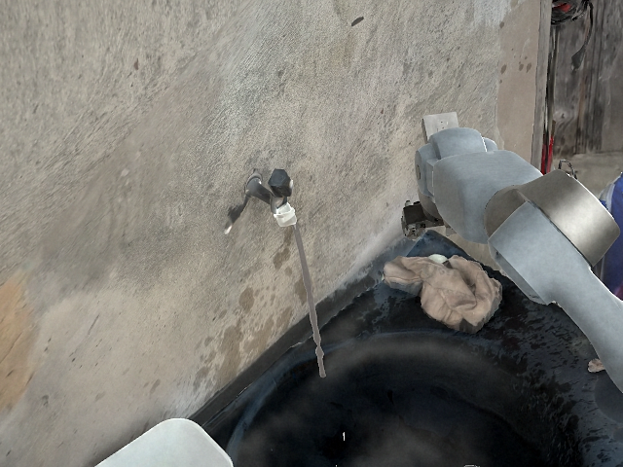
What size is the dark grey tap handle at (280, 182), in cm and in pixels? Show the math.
True size ≈ 3.2 cm
Opposite edges: (280, 168), (280, 196)
Apparent size = 196 − 168 = 28 px
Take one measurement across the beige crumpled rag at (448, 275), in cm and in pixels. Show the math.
True size ≈ 9.4 cm
Opposite edges: (422, 310), (463, 257)
Apparent size = √((463 − 422)² + (310 − 257)²) = 67 px
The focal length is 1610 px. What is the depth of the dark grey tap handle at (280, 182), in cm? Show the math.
Depth = focal length × true size ÷ apparent size = 1610 × 3.2 ÷ 28 = 184.0 cm
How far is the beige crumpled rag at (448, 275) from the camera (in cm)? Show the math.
Depth = focal length × true size ÷ apparent size = 1610 × 9.4 ÷ 67 = 225.9 cm
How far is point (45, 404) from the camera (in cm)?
179.1
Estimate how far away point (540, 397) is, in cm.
213.2
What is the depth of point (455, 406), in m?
2.221
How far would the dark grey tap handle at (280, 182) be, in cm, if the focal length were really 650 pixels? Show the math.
Depth = focal length × true size ÷ apparent size = 650 × 3.2 ÷ 28 = 74.3 cm
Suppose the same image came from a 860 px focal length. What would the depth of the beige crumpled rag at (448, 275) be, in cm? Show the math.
Depth = focal length × true size ÷ apparent size = 860 × 9.4 ÷ 67 = 120.7 cm
